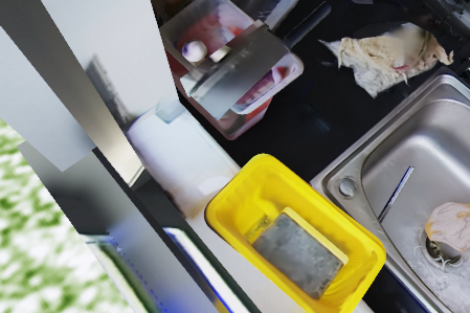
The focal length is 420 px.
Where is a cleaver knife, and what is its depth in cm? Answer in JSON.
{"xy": [215, 102], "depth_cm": 62.4}
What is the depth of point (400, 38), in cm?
92.0
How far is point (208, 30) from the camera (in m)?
0.728
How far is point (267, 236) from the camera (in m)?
0.562
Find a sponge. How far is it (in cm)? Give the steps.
Location: (319, 267)
Opposite edges: (269, 225), (333, 280)
Apparent span = √((333 - 269)² + (280 - 225)²) = 84 px
Physical span ≈ 11.0 cm
Depth = focal length · physical span / apparent span = 420 · 11.0 / 84 = 55.0 cm
